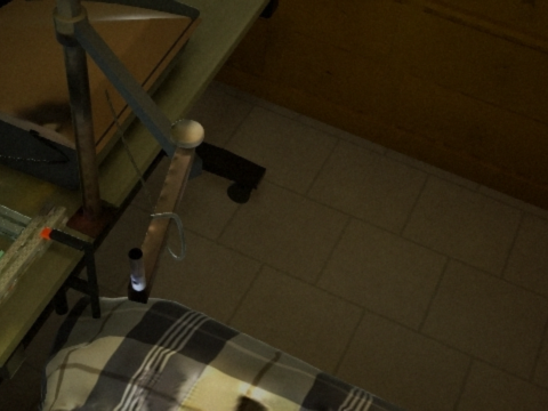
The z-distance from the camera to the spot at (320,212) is 2.5 m.
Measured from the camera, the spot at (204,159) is 2.4 m away.
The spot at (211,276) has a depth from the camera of 2.3 m.
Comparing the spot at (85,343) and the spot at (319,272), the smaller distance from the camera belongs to the spot at (85,343).
